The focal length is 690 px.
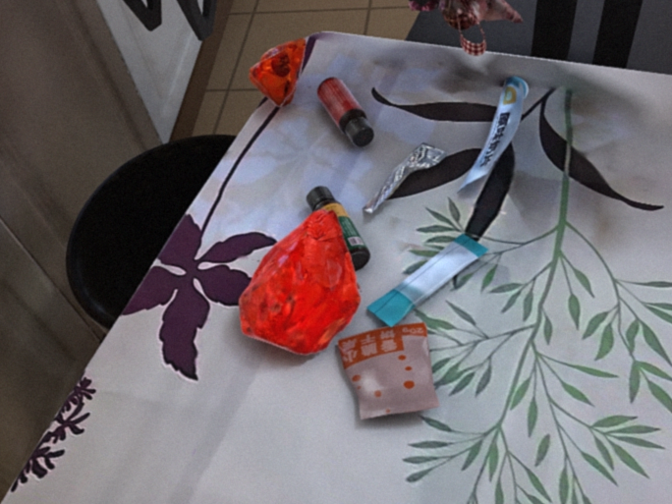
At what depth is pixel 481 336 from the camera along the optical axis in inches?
17.67

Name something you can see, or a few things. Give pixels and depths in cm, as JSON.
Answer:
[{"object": "snack packet", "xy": [402, 364], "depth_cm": 43.0}, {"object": "small bottle", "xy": [345, 103], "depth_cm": 56.8}]

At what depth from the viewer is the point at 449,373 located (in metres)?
0.436

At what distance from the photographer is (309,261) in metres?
0.446

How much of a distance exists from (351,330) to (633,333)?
18.1 cm

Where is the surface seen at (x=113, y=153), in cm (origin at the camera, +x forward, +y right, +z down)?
(117.8, -38.0, -16.8)

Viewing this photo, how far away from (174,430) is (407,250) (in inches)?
8.00

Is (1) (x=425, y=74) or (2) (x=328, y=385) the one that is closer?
(2) (x=328, y=385)

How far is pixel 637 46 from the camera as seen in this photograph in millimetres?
1137

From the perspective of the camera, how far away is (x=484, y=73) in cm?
60.8

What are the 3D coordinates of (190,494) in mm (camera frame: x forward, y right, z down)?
(411, -88, 146)

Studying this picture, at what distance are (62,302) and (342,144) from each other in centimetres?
62.7

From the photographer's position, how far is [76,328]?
1058mm

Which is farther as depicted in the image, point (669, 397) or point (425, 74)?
point (425, 74)

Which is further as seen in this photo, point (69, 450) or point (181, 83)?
point (181, 83)

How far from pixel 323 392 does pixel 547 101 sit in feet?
1.034

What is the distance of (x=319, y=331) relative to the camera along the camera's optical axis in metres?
0.445

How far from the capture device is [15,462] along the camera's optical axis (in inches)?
35.63
